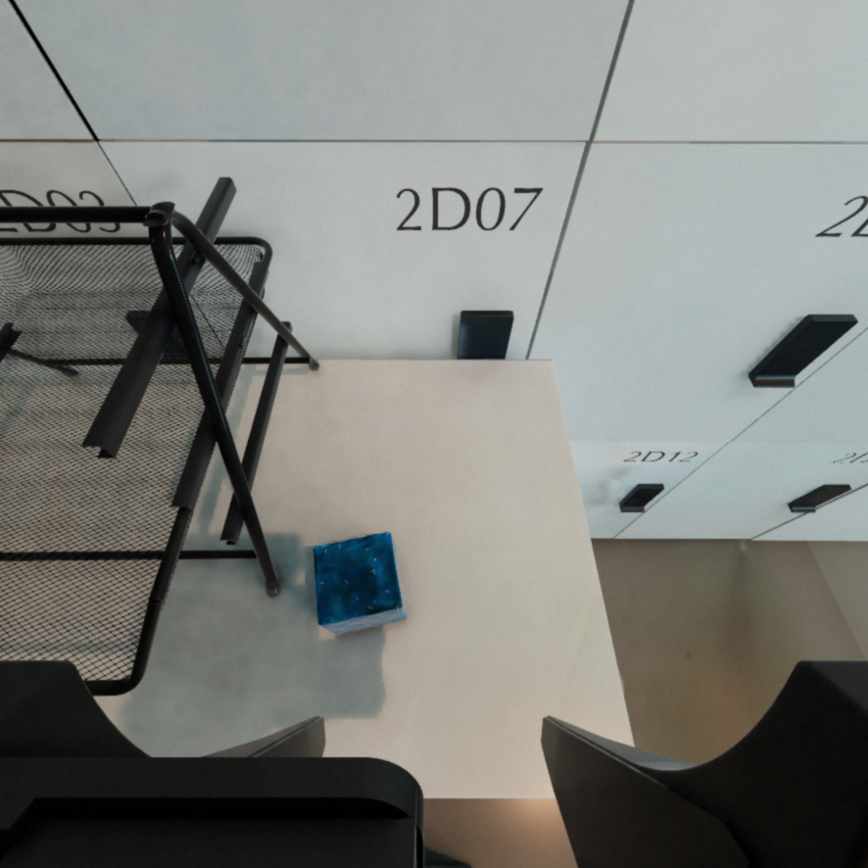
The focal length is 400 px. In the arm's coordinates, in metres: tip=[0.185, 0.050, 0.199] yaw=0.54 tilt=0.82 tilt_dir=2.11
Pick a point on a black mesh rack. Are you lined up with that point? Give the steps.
Black mesh rack: at (135, 385)
Spot straight below the gripper: (432, 706)
Gap right in the picture ≈ -0.137 m
Gap up in the picture ≈ 0.131 m
Picture right, in the arm's axes = (cos(yaw), sin(yaw)) = (cos(0.54), sin(0.54)) = (0.858, 0.514)
Picture up, in the arm's axes = (-sin(yaw), cos(yaw)) = (-0.514, 0.858)
Move = gap right × picture right + gap up × picture up = -0.137 × (0.858, 0.514) + 0.131 × (-0.514, 0.858) = (-0.185, 0.042) m
New position = tip + move = (0.185, 0.050) + (-0.185, 0.042) = (0.000, 0.092) m
Distance to move = √((-0.185)² + 0.042²) = 0.190 m
Lined up (within 0.02 m)? 0.190 ≥ 0.02, so no
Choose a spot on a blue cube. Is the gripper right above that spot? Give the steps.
Blue cube: at (348, 598)
Spot straight below the gripper: (432, 706)
Gap right in the picture ≈ -0.059 m
Gap up in the picture ≈ 0.065 m
Picture right, in the arm's axes = (cos(yaw), sin(yaw)) = (cos(0.54), sin(0.54)) = (0.858, 0.514)
Picture up, in the arm's axes = (-sin(yaw), cos(yaw)) = (-0.514, 0.858)
Move = gap right × picture right + gap up × picture up = -0.059 × (0.858, 0.514) + 0.065 × (-0.514, 0.858) = (-0.084, 0.025) m
New position = tip + move = (0.185, 0.050) + (-0.084, 0.025) = (0.101, 0.075) m
Distance to move = √((-0.084)² + 0.025²) = 0.088 m
Lined up (within 0.02 m)? 0.088 ≥ 0.02, so no
